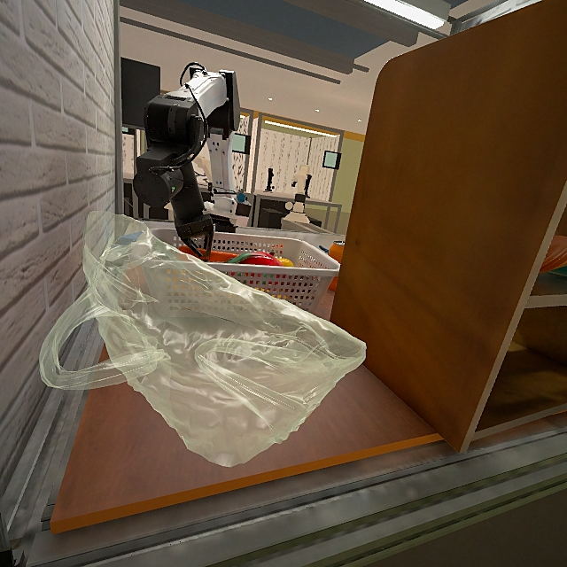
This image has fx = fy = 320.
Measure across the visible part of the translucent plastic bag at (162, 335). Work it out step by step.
True size ≈ 21.9 cm
Edge pixels: (79, 296), (316, 407)
Size in pixels = √((316 − 79)² + (407 − 296)²) = 262 px
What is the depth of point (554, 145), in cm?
24.5
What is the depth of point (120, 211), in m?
1.058
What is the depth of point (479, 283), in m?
0.299
